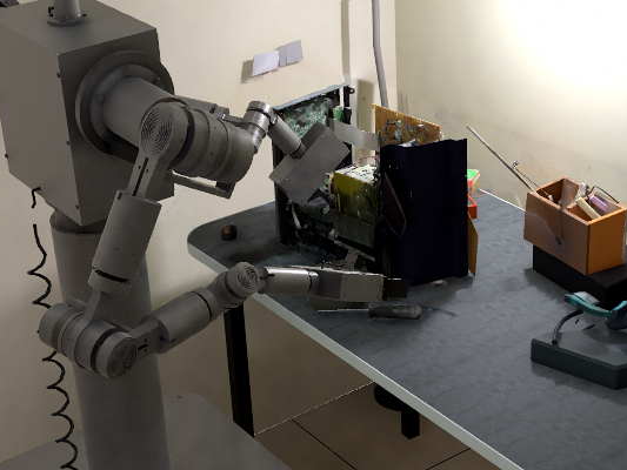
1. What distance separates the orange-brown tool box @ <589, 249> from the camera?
2.52 m.
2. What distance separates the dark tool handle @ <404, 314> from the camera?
2.52 m.
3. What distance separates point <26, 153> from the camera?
2.26 m.
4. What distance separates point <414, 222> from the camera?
2.57 m.
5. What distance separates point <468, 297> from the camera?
2.60 m.
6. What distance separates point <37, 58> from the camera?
2.10 m.
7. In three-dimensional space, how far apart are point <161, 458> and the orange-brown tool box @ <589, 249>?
0.89 m.
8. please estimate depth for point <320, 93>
2.77 m.
